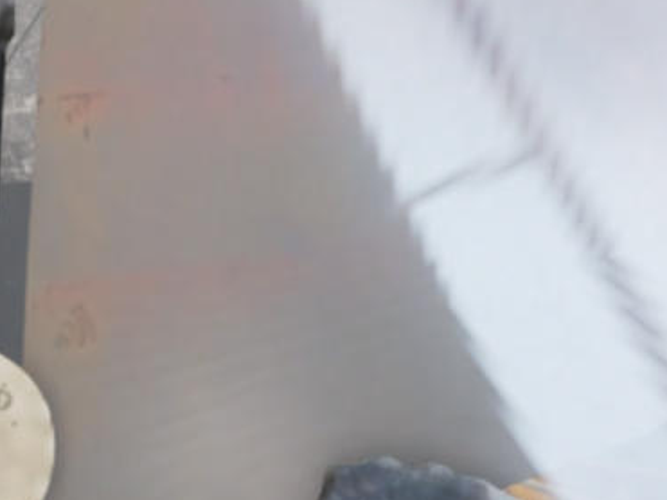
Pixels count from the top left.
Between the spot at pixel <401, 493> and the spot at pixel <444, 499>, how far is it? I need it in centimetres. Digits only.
1.8
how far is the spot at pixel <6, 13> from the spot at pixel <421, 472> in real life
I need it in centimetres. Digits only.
28.8
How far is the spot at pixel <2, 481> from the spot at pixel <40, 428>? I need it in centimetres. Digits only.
2.5
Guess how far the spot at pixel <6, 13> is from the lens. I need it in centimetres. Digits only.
21.4
